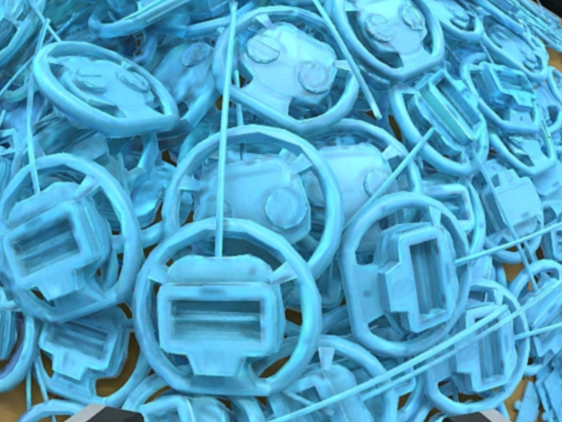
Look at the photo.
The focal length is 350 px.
[request] How much distance separates the camera from the light blue steering wheel located at (x=206, y=306) (inches)?
[reply] 7.0 in.
[request] How much distance separates the camera from the spot at (x=159, y=306) (inches)?
[reply] 6.6 in.
[request] How much distance separates the camera from the spot at (x=85, y=29) (inches)?
[reply] 10.0 in.
[request] How much distance separates the camera from the spot at (x=147, y=91) (inches)?
[reply] 8.7 in.
[request] How much distance separates the camera from the spot at (x=92, y=278) (inches)?
[reply] 7.3 in.
[request] How much distance separates the camera from the spot at (x=324, y=192) (inches)?
[reply] 8.0 in.
[request] In this picture, how far from the camera is the spot at (x=422, y=306) (inches)?
[reply] 8.0 in.
[request] What is the depth value of the spot at (x=280, y=118) (inches)?
[reply] 9.0 in.
